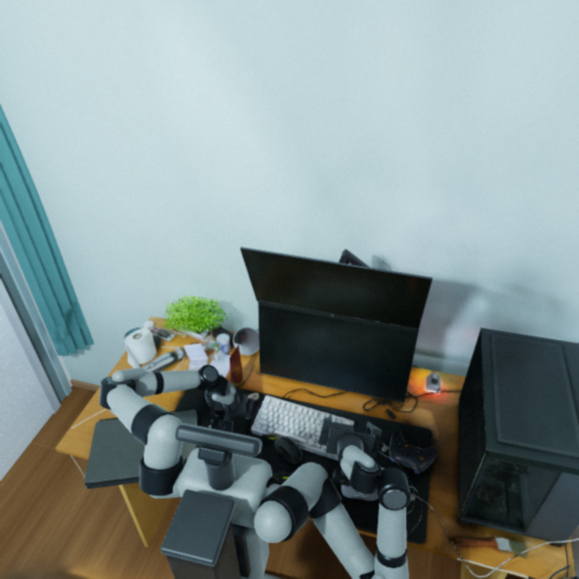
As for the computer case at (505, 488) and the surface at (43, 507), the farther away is the surface at (43, 507).
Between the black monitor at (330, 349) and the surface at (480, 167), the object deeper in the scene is the black monitor at (330, 349).
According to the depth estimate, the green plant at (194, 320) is 1.91 meters from the camera.
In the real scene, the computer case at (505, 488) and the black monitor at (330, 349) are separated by 0.67 meters, point to point.
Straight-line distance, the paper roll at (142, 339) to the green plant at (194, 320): 0.21 meters.
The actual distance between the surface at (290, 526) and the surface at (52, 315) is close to 1.74 meters.
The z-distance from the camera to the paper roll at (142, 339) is 1.92 meters.
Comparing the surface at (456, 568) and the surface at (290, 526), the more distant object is the surface at (456, 568).
